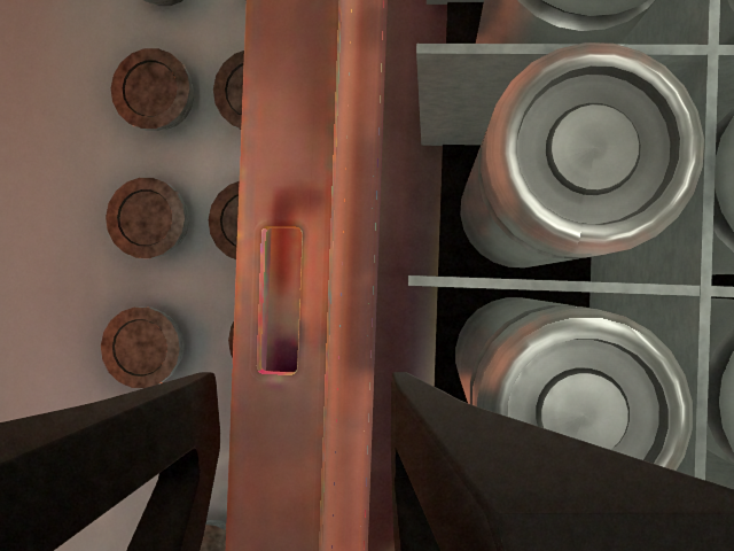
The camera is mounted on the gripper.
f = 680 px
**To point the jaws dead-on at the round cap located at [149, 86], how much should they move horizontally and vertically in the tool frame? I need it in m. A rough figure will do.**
left 0.05 metres, then up 0.04 metres

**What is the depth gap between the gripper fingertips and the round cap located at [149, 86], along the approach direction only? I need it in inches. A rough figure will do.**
4 inches

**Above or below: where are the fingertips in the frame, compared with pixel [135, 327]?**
below

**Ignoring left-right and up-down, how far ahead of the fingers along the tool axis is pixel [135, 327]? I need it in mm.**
81 millimetres

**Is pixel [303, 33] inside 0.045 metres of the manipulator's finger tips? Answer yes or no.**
no

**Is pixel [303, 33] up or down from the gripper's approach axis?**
up

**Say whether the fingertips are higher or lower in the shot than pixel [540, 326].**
lower

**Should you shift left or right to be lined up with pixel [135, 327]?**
left

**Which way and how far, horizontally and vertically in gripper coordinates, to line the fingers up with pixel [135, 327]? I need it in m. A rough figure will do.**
left 0.06 metres, then down 0.02 metres

